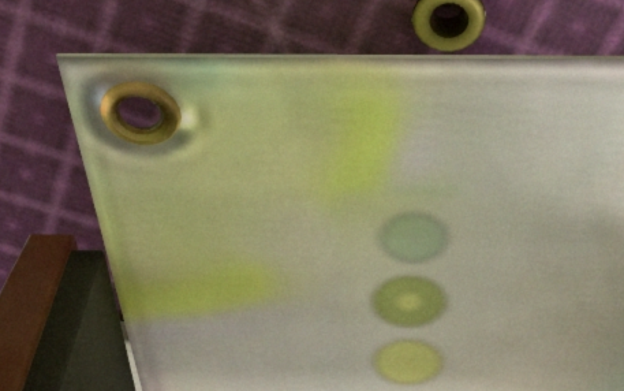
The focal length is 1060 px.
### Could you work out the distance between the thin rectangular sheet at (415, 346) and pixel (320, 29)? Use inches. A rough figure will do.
2 inches

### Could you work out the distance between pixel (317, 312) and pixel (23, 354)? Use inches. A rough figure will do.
1 inch

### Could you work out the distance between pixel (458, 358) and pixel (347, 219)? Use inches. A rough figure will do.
1 inch

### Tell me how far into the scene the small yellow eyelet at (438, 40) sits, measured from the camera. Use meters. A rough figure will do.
0.13 meters

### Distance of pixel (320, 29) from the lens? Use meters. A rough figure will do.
0.13 meters

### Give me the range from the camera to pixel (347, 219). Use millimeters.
98 millimeters

